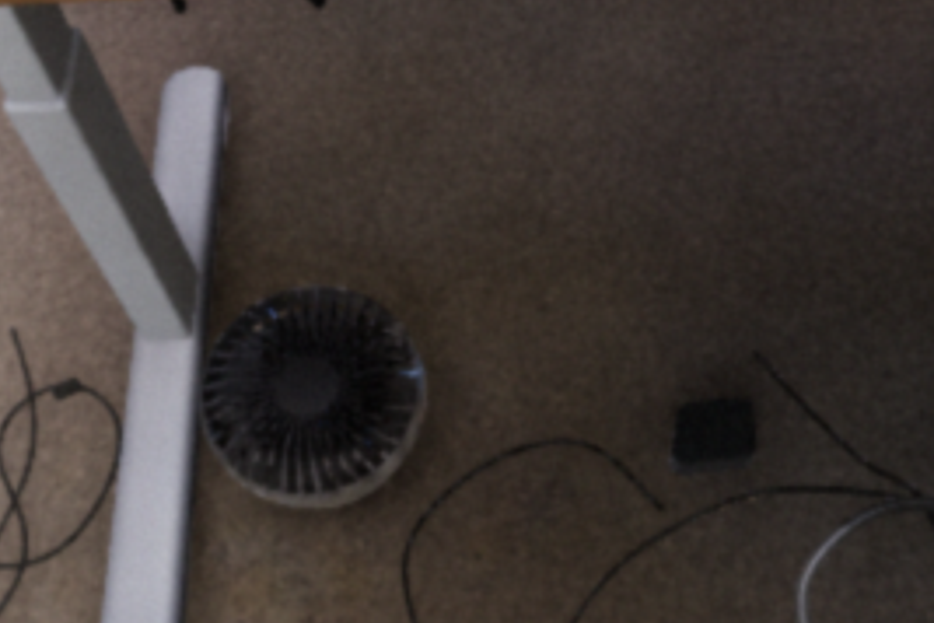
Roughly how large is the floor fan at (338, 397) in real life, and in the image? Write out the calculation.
True size ≈ 21.3 cm
Edge pixels: (199, 397), (426, 397)
Size in the image = 426 - 199 = 227 px
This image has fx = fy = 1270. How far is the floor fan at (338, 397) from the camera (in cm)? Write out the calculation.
Distance = focal length · true size / size in the image = 1270 · 21.3 / 227 = 119.2 cm
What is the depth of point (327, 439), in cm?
112.7
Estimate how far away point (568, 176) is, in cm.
132.8
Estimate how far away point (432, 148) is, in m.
1.365
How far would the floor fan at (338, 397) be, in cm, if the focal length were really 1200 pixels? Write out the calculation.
Distance = focal length · true size / size in the image = 1200 · 21.3 / 227 = 112.6 cm
